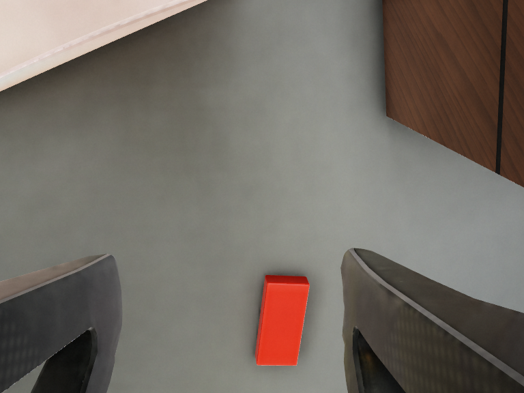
**Question:** The small red block: how wide (inches)?
**Answer:** Around 0.8 inches

**Question:** If I'm looking through this camera, how far away is the small red block (inches)?
**Answer:** Around 8.7 inches

